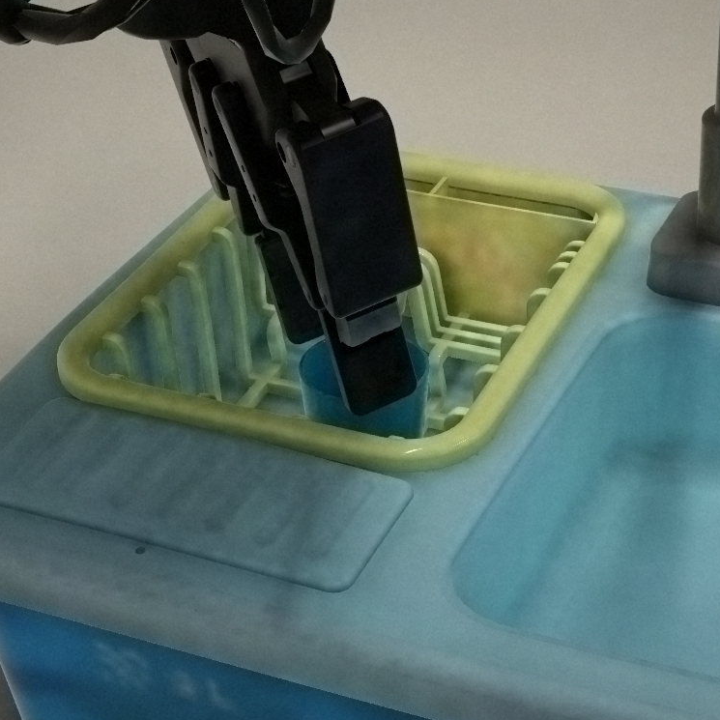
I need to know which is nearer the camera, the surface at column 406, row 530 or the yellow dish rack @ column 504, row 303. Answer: The surface at column 406, row 530.
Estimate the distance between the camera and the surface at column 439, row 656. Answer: It's about 530 mm away.
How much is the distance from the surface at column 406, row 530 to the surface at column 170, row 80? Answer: My estimate is 548 mm.
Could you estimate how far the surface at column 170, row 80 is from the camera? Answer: Looks like 1078 mm.
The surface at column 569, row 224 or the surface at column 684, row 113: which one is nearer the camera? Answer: Closer: the surface at column 569, row 224
